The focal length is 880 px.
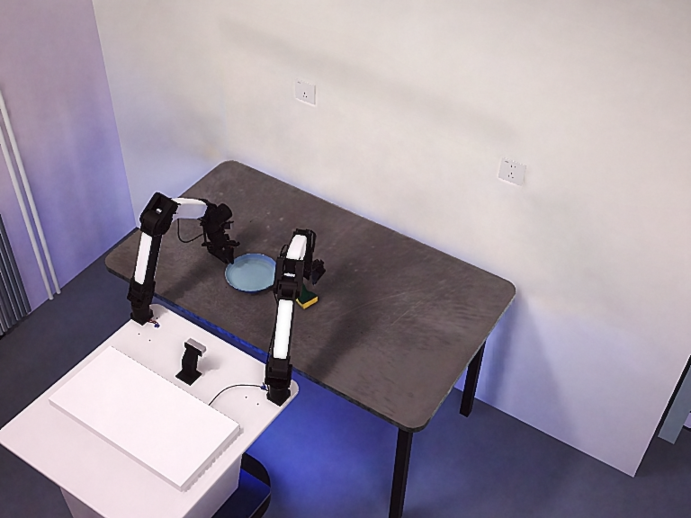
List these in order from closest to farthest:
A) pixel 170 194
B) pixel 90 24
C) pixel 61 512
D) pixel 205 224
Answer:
pixel 205 224 < pixel 61 512 < pixel 90 24 < pixel 170 194

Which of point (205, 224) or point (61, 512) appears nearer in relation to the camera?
point (205, 224)

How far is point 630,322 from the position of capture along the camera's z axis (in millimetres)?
3059

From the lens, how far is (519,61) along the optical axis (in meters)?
2.68

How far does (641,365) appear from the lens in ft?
10.34

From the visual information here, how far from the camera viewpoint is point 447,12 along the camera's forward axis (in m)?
2.72

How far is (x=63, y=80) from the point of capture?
3684 millimetres

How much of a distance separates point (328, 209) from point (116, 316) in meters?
1.24

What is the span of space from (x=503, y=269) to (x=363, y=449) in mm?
970

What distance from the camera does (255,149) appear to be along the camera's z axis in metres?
3.63

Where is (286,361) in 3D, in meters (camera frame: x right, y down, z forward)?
(-0.184, 0.320, 2.751)

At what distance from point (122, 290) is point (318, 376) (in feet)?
5.36

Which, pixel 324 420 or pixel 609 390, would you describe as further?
pixel 324 420

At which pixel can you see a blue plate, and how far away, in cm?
(246, 276), 324.5 cm

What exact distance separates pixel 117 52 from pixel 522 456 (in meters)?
2.40

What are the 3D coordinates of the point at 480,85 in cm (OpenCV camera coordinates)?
(43.1, -55.5, 281.6)

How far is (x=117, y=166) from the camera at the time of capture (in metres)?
4.21

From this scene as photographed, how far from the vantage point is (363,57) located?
3013mm
